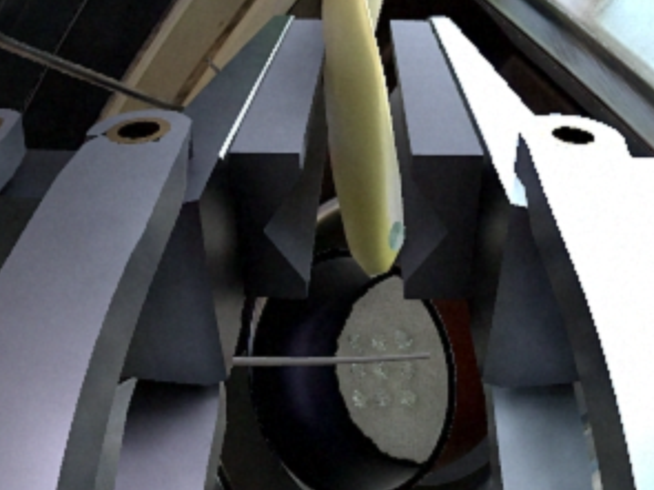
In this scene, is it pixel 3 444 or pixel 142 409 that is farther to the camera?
pixel 142 409

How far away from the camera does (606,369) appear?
0.027m

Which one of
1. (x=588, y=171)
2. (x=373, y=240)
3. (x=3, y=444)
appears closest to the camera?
(x=3, y=444)

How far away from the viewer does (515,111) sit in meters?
0.068

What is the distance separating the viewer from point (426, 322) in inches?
23.98

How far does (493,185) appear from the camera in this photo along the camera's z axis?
0.056 metres

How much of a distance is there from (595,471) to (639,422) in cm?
34.1

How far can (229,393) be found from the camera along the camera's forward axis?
844 mm

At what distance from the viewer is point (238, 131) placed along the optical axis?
0.215 ft

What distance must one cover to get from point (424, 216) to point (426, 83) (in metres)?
0.019

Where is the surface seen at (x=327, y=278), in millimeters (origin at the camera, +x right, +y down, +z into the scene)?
(0, 34, 611)

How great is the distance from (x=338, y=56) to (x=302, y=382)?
0.595 metres

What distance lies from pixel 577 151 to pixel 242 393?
32.47 inches

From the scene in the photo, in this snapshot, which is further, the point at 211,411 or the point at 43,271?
the point at 211,411

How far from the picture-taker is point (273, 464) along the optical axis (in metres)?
0.781

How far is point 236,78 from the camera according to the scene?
0.258ft

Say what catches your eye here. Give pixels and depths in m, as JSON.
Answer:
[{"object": "pale yellow spoon", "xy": [369, 185], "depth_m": 0.077}]

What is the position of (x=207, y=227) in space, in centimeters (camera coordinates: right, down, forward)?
(-1.1, -0.1, 5.4)
